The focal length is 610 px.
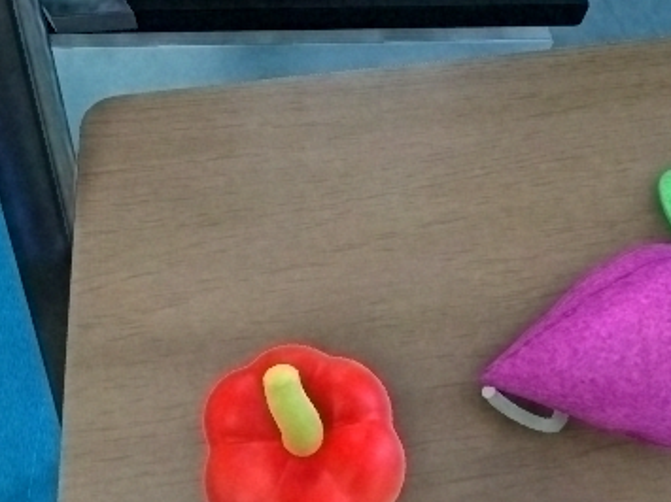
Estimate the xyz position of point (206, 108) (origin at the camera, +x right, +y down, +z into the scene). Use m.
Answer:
(-0.052, -0.058, 0.241)

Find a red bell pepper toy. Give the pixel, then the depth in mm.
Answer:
(303,404), 118 mm

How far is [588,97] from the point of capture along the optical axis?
25.2 cm

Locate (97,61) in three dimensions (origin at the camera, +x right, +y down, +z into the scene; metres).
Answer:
(-0.205, -0.164, 0.505)

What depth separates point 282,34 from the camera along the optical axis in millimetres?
506

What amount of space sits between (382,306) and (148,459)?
8.5cm

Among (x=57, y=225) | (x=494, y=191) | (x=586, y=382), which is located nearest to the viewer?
(x=586, y=382)

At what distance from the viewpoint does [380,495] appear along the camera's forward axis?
13.3 cm

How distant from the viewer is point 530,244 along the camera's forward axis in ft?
0.72

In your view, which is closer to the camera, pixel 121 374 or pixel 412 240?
pixel 121 374

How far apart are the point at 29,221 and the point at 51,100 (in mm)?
43

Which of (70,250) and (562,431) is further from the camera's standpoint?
(70,250)

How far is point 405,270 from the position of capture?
0.21 metres

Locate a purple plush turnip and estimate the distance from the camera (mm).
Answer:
(634, 348), 161 mm

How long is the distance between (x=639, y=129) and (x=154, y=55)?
39.5cm

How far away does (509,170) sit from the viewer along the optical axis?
23.3 centimetres

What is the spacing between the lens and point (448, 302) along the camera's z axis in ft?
0.68

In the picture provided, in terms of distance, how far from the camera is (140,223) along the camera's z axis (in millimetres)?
215

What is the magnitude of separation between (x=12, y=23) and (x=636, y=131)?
228 millimetres
